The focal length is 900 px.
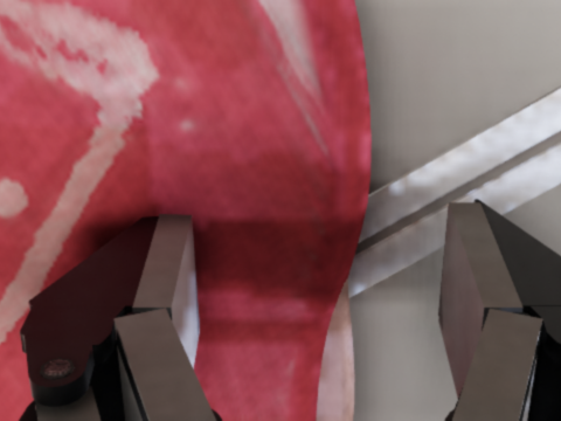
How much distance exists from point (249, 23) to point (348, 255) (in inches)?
1.97

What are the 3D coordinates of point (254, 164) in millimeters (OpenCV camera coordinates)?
(-5, -8, 159)

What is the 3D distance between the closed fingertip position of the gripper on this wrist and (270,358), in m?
0.023

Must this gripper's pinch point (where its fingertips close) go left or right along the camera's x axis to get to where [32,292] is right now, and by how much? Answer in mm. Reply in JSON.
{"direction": "left", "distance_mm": 55}

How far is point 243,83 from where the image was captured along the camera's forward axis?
0.490ft

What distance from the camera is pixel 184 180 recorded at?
0.534ft

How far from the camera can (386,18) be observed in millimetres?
164

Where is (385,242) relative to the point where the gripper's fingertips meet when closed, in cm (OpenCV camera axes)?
(1.3, -0.3, 0.4)

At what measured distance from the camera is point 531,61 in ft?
0.548

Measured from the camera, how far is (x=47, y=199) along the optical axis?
16.3cm

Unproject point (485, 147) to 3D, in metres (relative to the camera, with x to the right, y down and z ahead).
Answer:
(0.040, -0.012, 0.174)

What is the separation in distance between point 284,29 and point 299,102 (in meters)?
0.013

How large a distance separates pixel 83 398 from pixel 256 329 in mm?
57

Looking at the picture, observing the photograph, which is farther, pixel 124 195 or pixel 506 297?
pixel 124 195

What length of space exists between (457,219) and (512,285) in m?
0.024

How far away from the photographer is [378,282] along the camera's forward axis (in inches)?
7.35

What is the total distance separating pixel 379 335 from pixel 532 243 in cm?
4.8

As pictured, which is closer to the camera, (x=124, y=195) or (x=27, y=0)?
(x=27, y=0)

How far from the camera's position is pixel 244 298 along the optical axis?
17.6 cm

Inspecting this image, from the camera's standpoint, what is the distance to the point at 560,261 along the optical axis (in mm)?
151

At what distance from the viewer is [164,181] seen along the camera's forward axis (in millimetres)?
163

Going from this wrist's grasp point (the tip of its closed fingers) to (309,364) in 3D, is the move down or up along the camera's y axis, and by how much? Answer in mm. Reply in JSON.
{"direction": "down", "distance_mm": 22}

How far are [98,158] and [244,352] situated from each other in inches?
1.97

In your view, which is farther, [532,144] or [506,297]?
[532,144]

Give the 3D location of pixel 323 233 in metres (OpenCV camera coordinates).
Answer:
(0.008, 0.004, 0.165)
